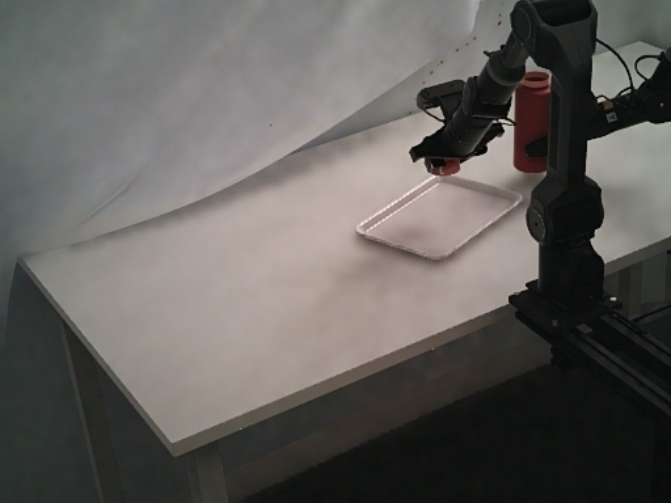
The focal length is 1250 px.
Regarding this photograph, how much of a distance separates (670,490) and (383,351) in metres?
0.46

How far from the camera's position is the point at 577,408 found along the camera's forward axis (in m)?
2.85

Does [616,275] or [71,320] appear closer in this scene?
[71,320]

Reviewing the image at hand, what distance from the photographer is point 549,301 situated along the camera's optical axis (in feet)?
5.88

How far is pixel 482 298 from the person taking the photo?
1906 millimetres

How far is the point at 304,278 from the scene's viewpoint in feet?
6.57

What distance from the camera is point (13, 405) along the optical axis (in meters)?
2.33

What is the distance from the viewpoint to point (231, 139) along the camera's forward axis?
2229 millimetres

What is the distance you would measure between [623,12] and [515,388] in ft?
2.93

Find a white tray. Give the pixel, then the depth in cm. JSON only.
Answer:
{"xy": [422, 228], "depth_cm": 210.8}

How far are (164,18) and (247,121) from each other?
0.24 meters

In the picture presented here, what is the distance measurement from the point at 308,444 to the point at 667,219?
108.5 cm

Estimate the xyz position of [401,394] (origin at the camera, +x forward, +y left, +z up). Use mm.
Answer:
(2953, -157, -340)

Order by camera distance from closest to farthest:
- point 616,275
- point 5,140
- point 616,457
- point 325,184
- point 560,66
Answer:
point 560,66, point 5,140, point 325,184, point 616,457, point 616,275

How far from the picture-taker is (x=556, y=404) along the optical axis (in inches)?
113.03

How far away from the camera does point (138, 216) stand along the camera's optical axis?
2.19m

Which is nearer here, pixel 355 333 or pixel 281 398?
pixel 281 398

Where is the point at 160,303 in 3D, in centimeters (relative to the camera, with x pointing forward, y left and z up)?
(197.5, 27.7, -8.2)
